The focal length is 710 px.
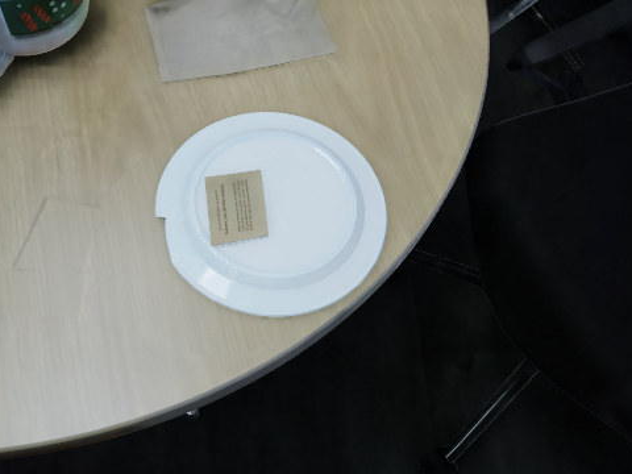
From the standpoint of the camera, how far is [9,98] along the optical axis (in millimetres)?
596

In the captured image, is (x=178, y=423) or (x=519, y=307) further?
(x=178, y=423)

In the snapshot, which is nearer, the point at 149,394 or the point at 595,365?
the point at 149,394

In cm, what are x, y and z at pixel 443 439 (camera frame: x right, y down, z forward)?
(22.2, 35.4, 125.2)

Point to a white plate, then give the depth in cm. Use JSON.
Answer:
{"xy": [312, 170], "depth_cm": 59.2}

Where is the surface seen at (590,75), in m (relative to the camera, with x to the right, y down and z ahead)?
(0.648, -0.381, 1.692)

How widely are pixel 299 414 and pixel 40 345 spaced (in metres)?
0.783

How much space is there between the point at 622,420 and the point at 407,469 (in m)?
0.477

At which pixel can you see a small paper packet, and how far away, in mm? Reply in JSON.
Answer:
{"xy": [233, 206], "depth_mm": 562}

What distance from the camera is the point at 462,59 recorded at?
0.685m

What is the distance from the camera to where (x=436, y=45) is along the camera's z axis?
0.688 metres

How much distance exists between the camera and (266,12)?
67.2 cm

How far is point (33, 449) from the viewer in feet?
1.585

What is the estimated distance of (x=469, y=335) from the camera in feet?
4.424

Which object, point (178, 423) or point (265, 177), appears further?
point (178, 423)

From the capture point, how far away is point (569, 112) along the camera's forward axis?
97.8 centimetres

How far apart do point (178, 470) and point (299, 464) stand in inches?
7.88

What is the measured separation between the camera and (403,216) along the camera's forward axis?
23.53 inches

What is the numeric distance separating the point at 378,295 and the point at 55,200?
0.874 metres
